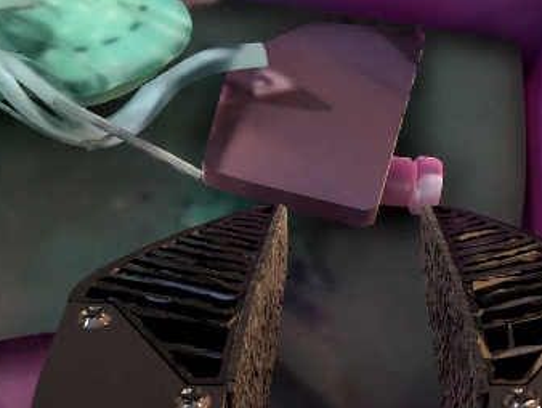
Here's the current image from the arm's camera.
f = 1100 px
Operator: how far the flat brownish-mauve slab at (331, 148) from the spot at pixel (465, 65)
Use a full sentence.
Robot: The distance separating the flat brownish-mauve slab at (331, 148) and the spot at pixel (465, 65) is roughly 5.8 cm.
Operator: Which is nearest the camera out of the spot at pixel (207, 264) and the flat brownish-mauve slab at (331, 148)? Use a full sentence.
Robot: Depth-wise, of the spot at pixel (207, 264) and the flat brownish-mauve slab at (331, 148), the nearer is the spot at pixel (207, 264).
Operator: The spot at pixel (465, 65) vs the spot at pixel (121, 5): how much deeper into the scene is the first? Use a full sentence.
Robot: The offset in depth of the spot at pixel (465, 65) relative to the spot at pixel (121, 5) is 3.8 cm.
